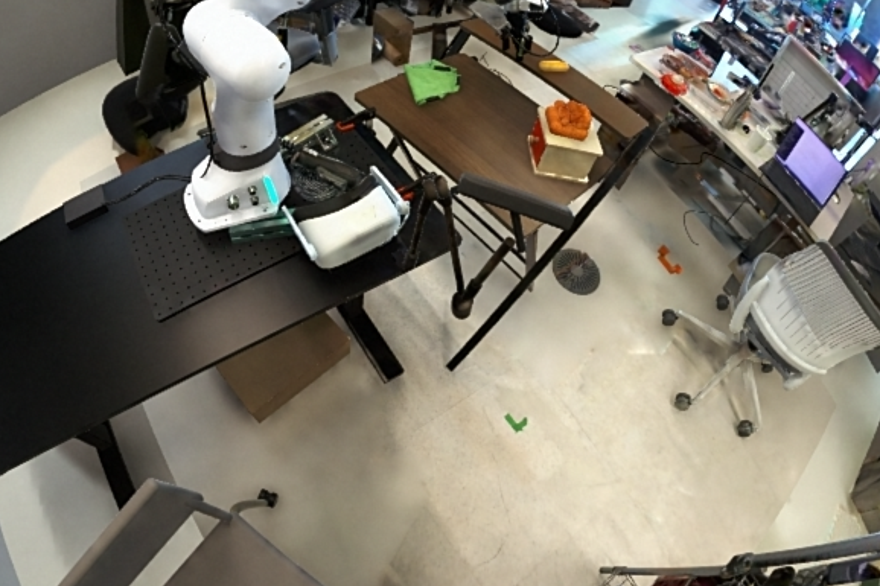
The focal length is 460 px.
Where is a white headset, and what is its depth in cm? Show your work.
Pixel: (366, 224)
Endpoints: (300, 241), (398, 195)
Size in pixels = sqrt((398 - 300)^2 + (241 - 195)^2) = 108 px
Physical size ≈ 19.6 cm
Depth = focal length * physical size / size in pixels = 460 * 19.6 / 108 = 83.5 cm
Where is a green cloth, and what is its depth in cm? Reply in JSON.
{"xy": [431, 87], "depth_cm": 124.1}
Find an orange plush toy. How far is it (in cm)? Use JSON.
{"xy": [574, 119], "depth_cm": 99.4}
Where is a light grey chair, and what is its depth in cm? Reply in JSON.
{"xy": [832, 321], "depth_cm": 99.4}
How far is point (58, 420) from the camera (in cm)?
70.2
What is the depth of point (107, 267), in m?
0.868
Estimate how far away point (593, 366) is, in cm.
164.7
